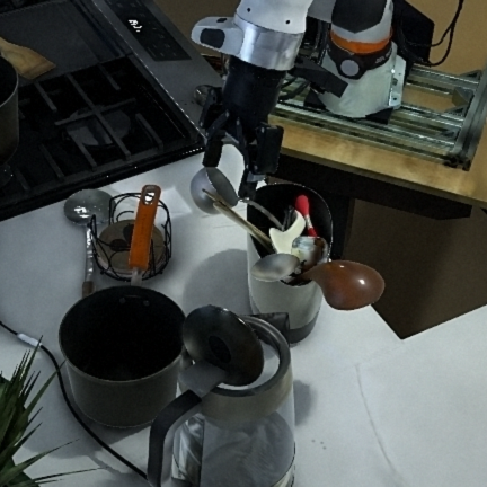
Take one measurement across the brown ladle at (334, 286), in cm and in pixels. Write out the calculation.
Real size: about 6.3 cm
Edge pixels: (327, 303), (348, 260)
Apparent size = sqrt((348 - 327)^2 + (303 - 260)^2) = 48 px
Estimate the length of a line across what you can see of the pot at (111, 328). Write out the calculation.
Real size: about 14.9 cm
Edge pixels: (62, 321), (171, 299)
Apparent size = sqrt((171 - 62)^2 + (321 - 299)^2) = 111 px
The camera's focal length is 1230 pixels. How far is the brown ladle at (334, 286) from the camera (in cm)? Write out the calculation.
Distance = focal length * real size / apparent size = 1230 * 6.3 / 48 = 161.4 cm
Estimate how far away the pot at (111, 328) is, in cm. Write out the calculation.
Distance = focal length * real size / apparent size = 1230 * 14.9 / 111 = 165.1 cm
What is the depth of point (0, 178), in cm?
202.8
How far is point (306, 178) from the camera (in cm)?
241.2
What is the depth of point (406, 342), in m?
1.746
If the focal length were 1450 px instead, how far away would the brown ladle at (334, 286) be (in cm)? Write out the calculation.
Distance = focal length * real size / apparent size = 1450 * 6.3 / 48 = 190.3 cm
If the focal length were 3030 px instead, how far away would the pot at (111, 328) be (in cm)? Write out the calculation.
Distance = focal length * real size / apparent size = 3030 * 14.9 / 111 = 406.7 cm
